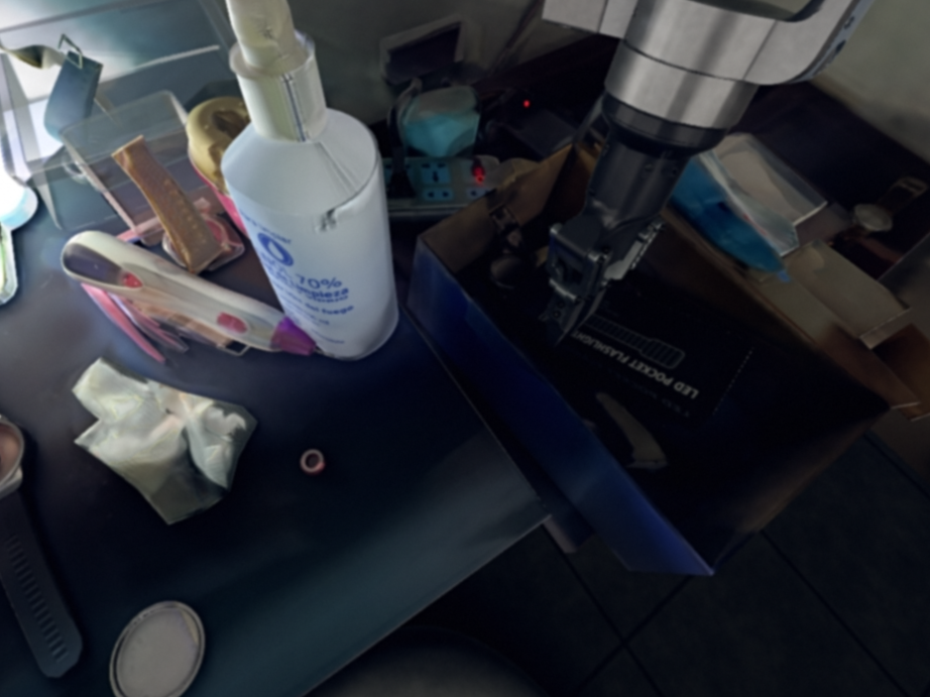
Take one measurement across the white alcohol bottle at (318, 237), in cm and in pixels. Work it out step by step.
True size ≈ 6.9 cm
Edges: (255, 249), (389, 225)
Size in the image = √((389 − 255)² + (249 − 225)²) = 136 px
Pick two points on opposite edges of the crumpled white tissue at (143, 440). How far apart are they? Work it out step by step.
True size ≈ 8.5 cm
Edges: (96, 421), (232, 476)
Size in the image = √((232 − 96)² + (476 − 421)²) = 147 px
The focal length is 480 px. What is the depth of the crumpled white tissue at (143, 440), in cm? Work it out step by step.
Depth = focal length × true size / size in the image = 480 × 8.5 / 147 = 27.8 cm
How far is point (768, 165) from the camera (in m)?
0.62
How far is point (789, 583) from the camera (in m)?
0.81
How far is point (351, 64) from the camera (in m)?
0.59
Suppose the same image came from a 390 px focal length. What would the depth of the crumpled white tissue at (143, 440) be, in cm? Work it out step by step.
Depth = focal length × true size / size in the image = 390 × 8.5 / 147 = 22.6 cm
